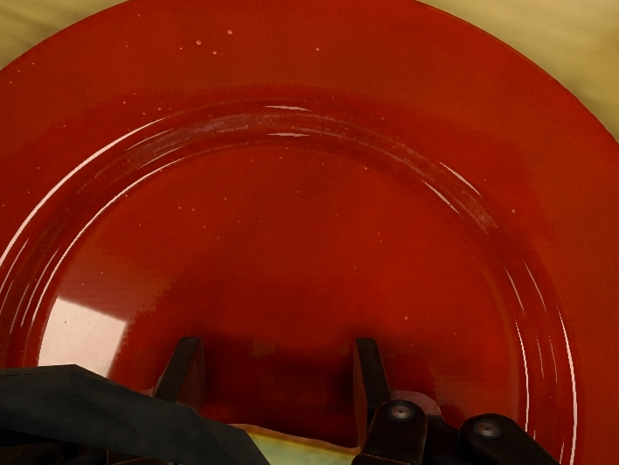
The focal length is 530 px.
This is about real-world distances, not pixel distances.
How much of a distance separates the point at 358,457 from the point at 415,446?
16 mm

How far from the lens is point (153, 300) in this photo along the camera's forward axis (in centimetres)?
17.5

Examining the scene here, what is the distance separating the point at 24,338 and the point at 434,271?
13.6 centimetres

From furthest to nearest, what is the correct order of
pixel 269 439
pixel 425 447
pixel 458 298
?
1. pixel 458 298
2. pixel 269 439
3. pixel 425 447

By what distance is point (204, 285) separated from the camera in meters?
0.17

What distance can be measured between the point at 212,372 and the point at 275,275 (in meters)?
0.04

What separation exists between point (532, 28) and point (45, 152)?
16.9cm

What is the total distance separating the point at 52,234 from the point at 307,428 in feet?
0.34

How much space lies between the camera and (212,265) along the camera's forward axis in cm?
17.6

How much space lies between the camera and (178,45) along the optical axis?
166 mm

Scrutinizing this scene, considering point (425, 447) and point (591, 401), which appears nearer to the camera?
point (425, 447)

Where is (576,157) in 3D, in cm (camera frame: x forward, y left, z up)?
(16.0, -8.0, 2.3)

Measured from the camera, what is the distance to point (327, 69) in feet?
0.55

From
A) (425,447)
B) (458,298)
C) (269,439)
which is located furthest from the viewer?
(458,298)

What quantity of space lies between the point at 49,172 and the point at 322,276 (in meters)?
0.09

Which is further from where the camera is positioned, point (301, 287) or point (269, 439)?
point (301, 287)

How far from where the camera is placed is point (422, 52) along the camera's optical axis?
0.537ft

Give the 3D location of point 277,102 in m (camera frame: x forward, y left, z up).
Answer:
(0.171, 0.010, 0.042)

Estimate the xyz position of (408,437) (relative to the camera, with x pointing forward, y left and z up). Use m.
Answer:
(0.114, -0.021, -0.044)

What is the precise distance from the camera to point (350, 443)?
0.17 meters

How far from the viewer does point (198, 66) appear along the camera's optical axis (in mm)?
168

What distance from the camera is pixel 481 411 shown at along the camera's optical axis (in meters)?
0.17
